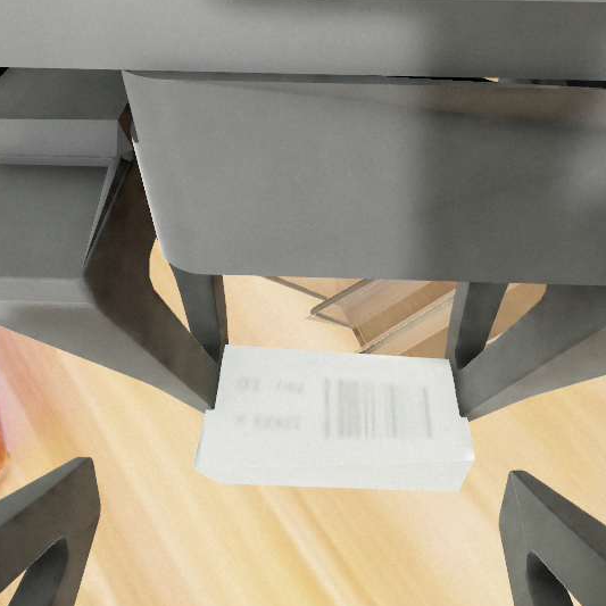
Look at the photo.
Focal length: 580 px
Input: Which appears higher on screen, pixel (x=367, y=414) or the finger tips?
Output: pixel (x=367, y=414)
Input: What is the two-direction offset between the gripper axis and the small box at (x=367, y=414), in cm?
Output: right: 1.4; up: 0.7
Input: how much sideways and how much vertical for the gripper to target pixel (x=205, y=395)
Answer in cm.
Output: left: 1.9; up: 1.5
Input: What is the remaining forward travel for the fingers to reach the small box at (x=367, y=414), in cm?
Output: 1.5
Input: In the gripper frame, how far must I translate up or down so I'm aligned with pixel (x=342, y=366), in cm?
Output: up: 1.1
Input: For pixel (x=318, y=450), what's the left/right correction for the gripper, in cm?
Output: right: 0.3
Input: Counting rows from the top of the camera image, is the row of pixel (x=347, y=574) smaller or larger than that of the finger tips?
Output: larger
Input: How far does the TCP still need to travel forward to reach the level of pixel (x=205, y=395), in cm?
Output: 1.0
